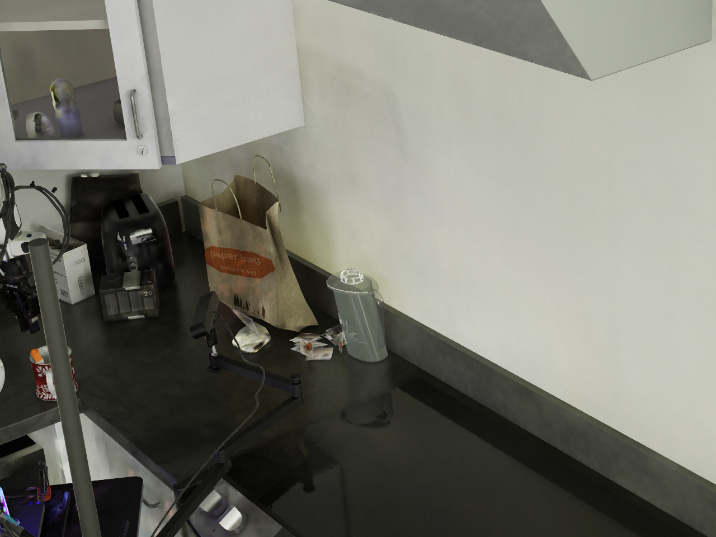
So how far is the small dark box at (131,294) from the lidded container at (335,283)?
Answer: 0.57 meters.
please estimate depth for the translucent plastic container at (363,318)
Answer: 3.32 meters.
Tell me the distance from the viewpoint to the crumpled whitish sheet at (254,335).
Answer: 3.50 meters.
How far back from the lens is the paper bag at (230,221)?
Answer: 3.41 meters.
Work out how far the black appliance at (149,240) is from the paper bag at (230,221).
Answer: 0.38 meters.
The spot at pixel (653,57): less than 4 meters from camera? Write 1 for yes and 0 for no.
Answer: 1
